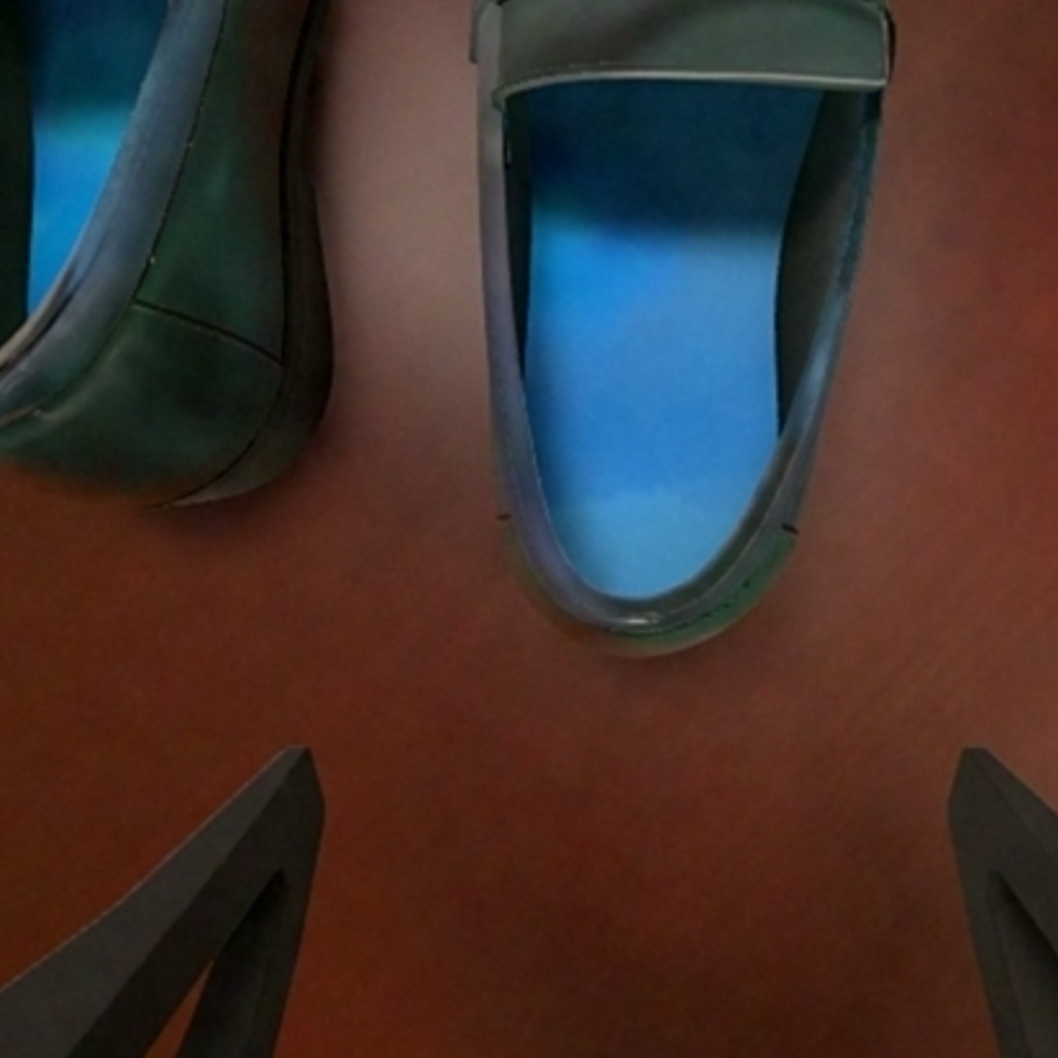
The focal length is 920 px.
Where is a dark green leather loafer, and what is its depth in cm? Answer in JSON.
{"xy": [657, 375], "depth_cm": 23.5}
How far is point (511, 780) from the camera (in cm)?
26.4
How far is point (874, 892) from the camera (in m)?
0.260
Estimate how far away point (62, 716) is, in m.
0.268
